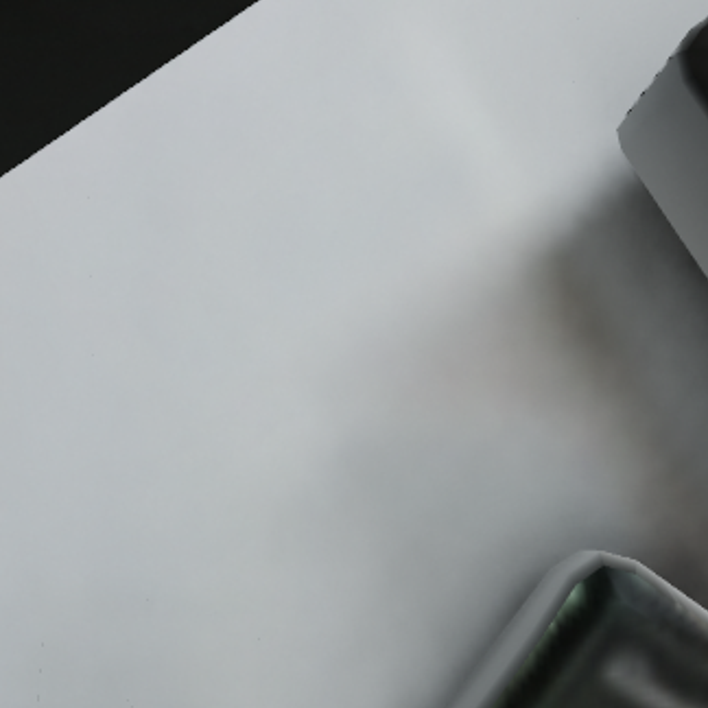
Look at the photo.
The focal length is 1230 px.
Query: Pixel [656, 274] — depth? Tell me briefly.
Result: The camera depth at pixel [656, 274] is 13.9cm.
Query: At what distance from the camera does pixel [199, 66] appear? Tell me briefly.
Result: Measured from the camera, pixel [199, 66] is 14.1cm away.
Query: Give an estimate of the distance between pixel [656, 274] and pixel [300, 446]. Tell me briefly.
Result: A string stretched from pixel [656, 274] to pixel [300, 446] would measure 4.5cm.
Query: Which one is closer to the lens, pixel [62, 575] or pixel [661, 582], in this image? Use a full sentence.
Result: Of pixel [661, 582] and pixel [62, 575], the one nearer the lens is pixel [661, 582].
